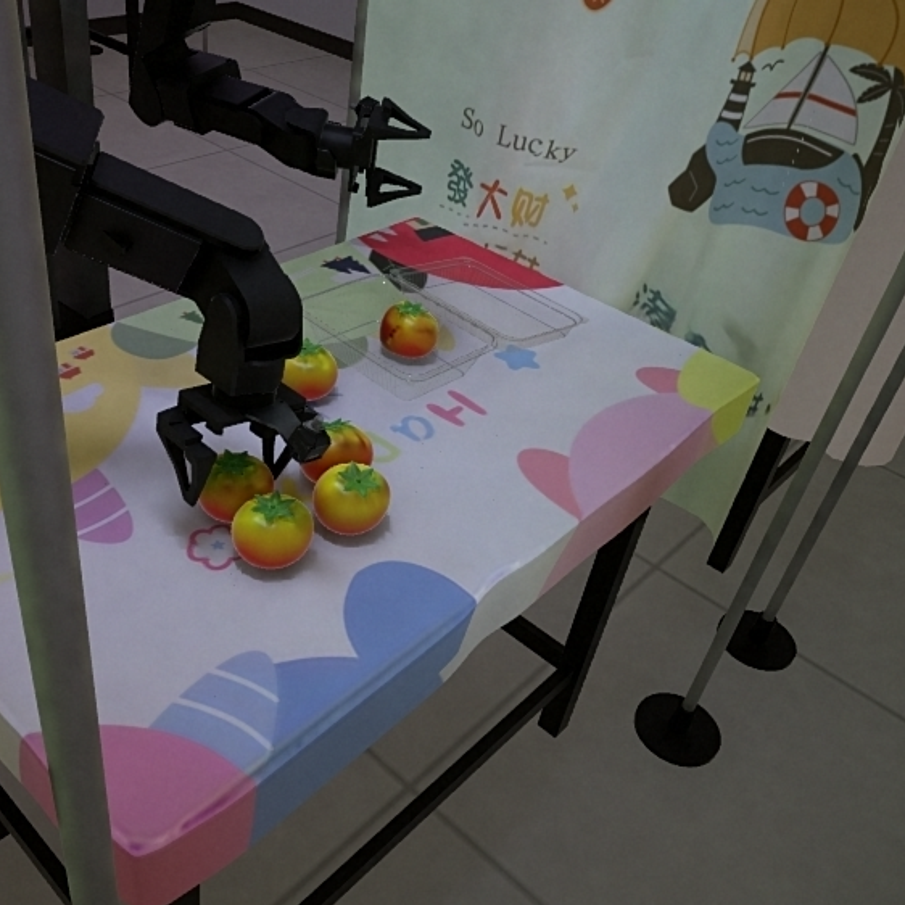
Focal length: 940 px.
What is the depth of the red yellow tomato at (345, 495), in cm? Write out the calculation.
True size ≈ 7.2 cm
Opposite edges: (317, 481), (384, 515)
Size in the image = sqrt((384 - 317)^2 + (515 - 481)^2) = 75 px
Depth = focal length * true size / size in the image = 940 * 7.2 / 75 = 90.2 cm
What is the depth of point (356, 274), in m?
1.347
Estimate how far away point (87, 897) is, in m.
0.436
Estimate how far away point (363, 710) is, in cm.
77.0
